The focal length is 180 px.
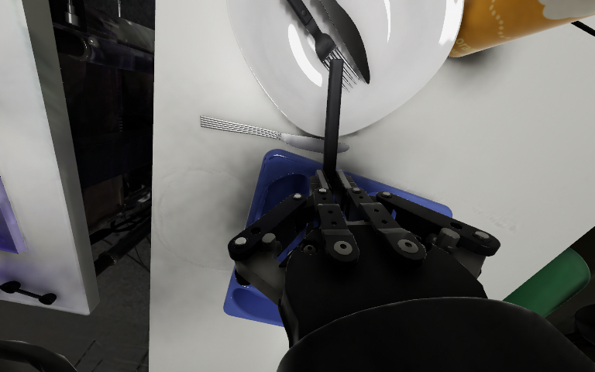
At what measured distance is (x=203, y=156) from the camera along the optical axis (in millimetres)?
269

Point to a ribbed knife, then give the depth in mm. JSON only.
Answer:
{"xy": [301, 142], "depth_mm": 256}

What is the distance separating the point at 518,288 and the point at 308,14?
68.3cm

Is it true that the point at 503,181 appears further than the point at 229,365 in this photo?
No

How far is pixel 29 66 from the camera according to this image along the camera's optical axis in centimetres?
20.5

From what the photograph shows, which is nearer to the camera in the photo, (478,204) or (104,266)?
(478,204)

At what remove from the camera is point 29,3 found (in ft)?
0.62

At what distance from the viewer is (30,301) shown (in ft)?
1.23

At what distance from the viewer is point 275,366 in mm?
521

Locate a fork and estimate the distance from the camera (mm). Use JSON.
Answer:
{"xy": [325, 40], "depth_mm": 202}

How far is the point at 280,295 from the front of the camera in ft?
0.23

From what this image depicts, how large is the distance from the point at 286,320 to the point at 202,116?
25.9cm

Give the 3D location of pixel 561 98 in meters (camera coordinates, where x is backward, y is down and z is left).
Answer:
(-0.235, -0.115, -0.346)

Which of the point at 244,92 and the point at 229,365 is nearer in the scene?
the point at 244,92

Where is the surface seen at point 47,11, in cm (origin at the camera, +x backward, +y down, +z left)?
(-20.4, -19.9, 28.5)

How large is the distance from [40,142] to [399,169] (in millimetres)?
504

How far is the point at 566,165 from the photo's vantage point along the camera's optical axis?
0.27 meters

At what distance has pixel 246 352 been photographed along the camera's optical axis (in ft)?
1.61

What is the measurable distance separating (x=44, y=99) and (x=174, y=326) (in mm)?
509
